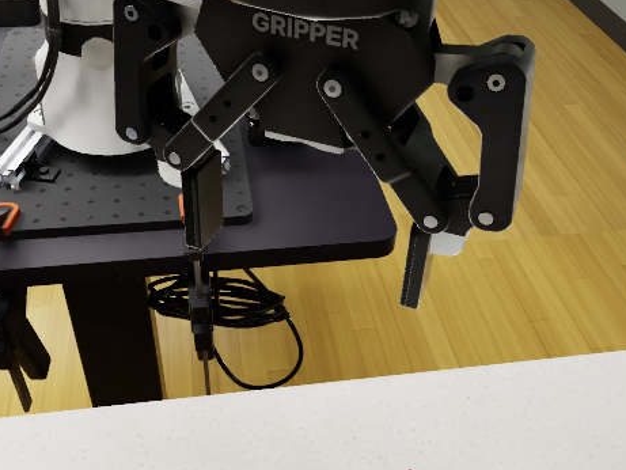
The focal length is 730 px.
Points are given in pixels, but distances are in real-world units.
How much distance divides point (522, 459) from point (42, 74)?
564mm

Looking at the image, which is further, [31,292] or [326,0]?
[31,292]

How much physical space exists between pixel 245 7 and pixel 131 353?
2.339 ft

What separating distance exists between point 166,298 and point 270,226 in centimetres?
14.7

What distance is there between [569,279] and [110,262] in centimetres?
157.5

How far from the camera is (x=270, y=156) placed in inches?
33.49

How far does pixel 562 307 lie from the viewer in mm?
1905

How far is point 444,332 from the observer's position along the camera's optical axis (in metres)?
1.822

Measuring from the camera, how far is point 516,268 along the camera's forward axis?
2.018m

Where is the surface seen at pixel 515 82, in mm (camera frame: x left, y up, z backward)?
(-59, 45, -212)

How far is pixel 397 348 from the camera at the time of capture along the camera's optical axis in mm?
1775

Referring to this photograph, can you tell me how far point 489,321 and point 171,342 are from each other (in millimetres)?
799

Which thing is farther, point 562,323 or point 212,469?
point 562,323

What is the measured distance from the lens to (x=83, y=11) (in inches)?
26.88

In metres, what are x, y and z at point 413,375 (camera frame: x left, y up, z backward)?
(-0.084, -0.117, -0.607)

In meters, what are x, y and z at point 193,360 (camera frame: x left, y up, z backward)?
(0.282, -0.297, -1.722)

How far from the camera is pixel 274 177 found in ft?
2.691

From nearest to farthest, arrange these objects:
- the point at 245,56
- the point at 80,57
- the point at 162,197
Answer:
the point at 245,56
the point at 80,57
the point at 162,197

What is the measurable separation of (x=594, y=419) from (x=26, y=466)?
0.435 meters

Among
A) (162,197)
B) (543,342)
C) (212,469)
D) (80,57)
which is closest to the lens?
(212,469)

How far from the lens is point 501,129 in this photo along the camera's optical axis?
22.2 centimetres

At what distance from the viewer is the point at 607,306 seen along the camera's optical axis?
1.916 metres

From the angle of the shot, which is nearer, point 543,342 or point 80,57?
point 80,57
